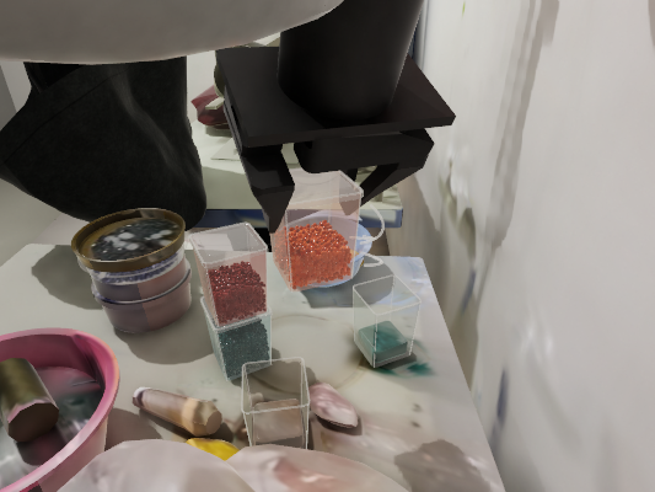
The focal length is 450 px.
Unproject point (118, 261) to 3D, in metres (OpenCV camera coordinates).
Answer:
(-0.189, 0.014, 0.407)

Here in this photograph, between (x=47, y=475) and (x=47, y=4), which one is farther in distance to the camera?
(x=47, y=475)

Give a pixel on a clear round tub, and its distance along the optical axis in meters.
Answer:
(164, 271), 0.438 meters

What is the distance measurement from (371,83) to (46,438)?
1.025 feet

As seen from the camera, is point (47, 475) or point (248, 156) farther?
point (47, 475)

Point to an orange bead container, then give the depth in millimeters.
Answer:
(309, 241), 271 millimeters

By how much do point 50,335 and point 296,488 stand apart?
232 millimetres

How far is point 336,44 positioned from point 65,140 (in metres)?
0.42

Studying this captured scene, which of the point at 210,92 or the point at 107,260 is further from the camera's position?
the point at 210,92

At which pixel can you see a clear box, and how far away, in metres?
[386, 322], 0.391 metres

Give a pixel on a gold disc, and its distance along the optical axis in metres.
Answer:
[127,236], 0.457 metres

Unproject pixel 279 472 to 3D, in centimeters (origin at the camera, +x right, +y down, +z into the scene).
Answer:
(-3.2, 15.3, 30.2)

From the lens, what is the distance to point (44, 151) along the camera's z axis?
18.78 inches

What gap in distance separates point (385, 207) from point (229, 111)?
492 millimetres

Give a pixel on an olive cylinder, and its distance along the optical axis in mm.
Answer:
[25,391], 303 mm

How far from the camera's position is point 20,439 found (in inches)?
11.65

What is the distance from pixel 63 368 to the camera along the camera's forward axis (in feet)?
1.21

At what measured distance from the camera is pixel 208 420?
0.34 metres

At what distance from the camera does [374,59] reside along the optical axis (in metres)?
0.18

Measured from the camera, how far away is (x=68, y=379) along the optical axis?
354 millimetres

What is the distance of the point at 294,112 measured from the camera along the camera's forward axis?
19.6cm

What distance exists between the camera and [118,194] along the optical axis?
541 mm
